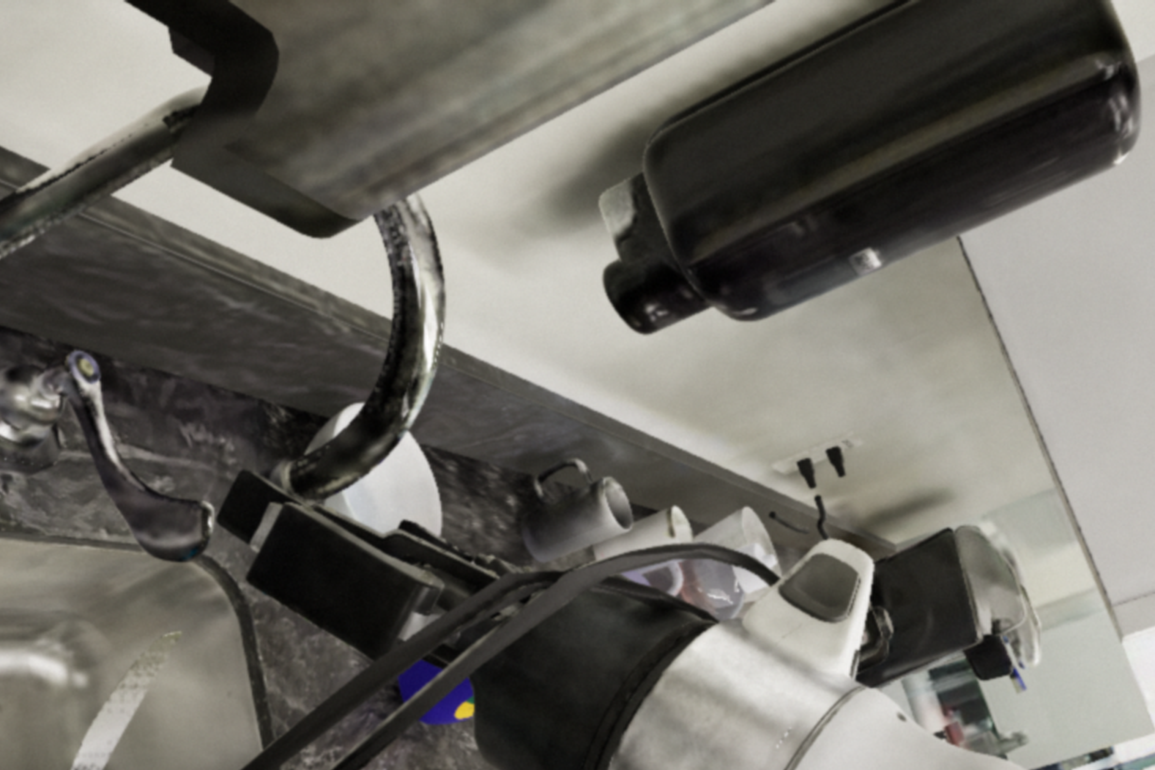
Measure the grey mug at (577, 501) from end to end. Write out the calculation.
Physical size ≈ 10.0 cm
Edges: (520, 523), (620, 486)
Apparent size = √((620 - 520)² + (523 - 486)²) = 107 px
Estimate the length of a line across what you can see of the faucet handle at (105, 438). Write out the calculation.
Physical size ≈ 11.9 cm
Edges: (47, 366), (199, 555)
Apparent size = √((199 - 47)² + (555 - 366)²) = 243 px
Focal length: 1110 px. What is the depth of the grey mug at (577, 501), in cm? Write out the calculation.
Depth = focal length · physical size / apparent size = 1110 · 10.0 / 107 = 103.7 cm
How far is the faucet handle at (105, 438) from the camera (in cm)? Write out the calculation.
Depth = focal length · physical size / apparent size = 1110 · 11.9 / 243 = 54.4 cm
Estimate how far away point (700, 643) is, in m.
0.33
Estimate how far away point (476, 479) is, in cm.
99.9
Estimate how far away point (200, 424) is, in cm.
69.3
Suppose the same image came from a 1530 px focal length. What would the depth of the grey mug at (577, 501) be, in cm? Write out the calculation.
Depth = focal length · physical size / apparent size = 1530 · 10.0 / 107 = 143.0 cm
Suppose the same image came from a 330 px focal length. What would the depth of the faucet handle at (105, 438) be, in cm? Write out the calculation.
Depth = focal length · physical size / apparent size = 330 · 11.9 / 243 = 16.2 cm
